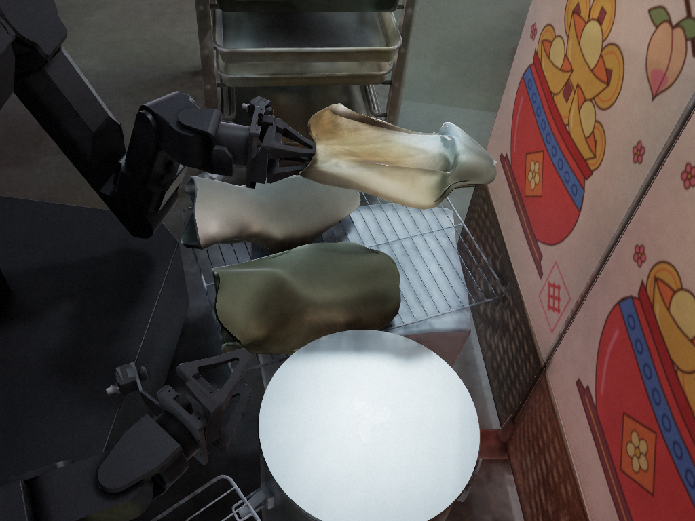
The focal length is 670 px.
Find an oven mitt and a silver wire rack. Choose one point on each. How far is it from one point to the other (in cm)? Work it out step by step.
Oven mitt: pixel (438, 161), depth ≈ 100.4 cm
Silver wire rack: pixel (194, 493), depth ≈ 80.0 cm
Gap across the image ≈ 53.3 cm
Depth gap = 100.4 − 80.0 = 20.4 cm
Total distance = √(gap across the image² + depth gap²) = √(53.3² + 20.4²) = 57.1 cm
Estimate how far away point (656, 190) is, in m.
0.776
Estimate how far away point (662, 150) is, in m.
0.764
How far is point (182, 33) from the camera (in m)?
2.243
